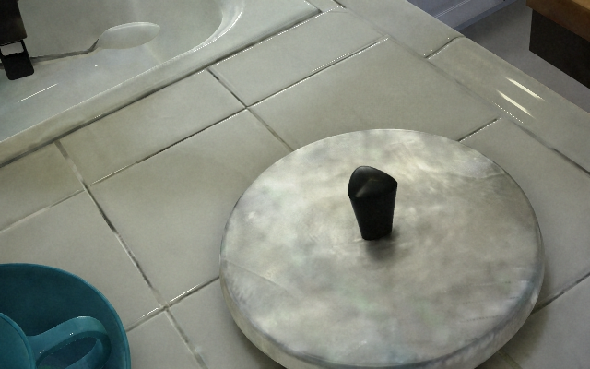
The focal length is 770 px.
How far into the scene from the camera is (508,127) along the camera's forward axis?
44.4 cm

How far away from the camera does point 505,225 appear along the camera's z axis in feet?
1.18

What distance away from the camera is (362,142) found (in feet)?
1.36

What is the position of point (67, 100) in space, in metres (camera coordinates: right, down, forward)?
(-0.258, -0.096, 0.872)

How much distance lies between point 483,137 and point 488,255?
111 millimetres

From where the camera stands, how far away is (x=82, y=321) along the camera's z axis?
0.32 meters

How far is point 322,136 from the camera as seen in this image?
46.1 centimetres

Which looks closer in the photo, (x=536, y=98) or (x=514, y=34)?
(x=536, y=98)

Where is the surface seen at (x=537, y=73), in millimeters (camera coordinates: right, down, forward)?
(602, -275, 1901)

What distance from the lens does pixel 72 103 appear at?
866 millimetres

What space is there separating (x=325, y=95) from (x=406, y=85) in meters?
0.05

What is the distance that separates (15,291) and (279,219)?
0.429 feet

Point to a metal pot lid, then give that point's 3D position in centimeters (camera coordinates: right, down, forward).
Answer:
[369,254], at (3.5, 3.2, 35.8)

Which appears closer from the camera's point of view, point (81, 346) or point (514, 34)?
point (81, 346)

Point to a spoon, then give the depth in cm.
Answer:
(124, 38), 65.3 cm

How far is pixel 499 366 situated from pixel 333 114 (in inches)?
7.70

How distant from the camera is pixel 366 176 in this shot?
0.35 meters

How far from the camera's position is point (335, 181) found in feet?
1.30

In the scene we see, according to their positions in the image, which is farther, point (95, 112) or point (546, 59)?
point (546, 59)
